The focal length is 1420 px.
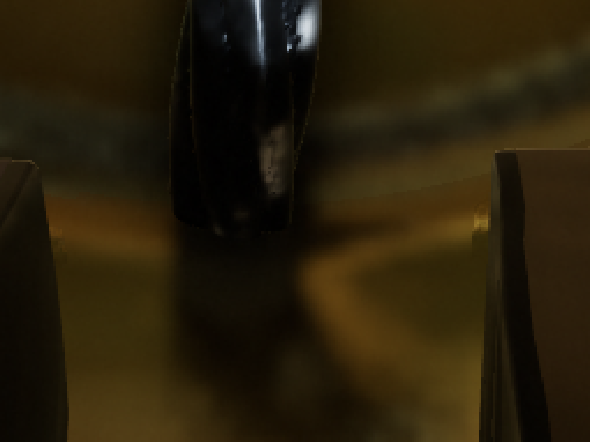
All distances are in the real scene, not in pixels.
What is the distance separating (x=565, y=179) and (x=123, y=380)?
0.102 m

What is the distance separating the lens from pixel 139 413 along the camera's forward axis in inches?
6.80

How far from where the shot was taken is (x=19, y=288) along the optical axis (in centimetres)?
8.6

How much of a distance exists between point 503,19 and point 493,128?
16 millimetres

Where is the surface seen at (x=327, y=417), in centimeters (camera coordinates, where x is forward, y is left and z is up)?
(17.1, -0.4, -2.4)

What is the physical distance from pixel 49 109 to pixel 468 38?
0.188ft

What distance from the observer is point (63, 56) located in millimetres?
190

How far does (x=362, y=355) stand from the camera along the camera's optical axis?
0.179 meters

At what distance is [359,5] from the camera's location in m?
0.185

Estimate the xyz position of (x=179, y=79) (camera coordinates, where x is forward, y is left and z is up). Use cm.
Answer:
(18.0, 1.5, 1.8)

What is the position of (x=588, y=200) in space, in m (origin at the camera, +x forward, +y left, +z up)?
(0.082, -0.017, 0.001)

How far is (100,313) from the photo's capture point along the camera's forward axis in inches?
7.28

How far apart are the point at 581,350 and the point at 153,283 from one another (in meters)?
0.126

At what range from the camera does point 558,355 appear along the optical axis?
2.68 inches

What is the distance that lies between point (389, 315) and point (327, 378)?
13 mm

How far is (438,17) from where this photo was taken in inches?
7.30

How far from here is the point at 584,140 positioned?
18.9 cm
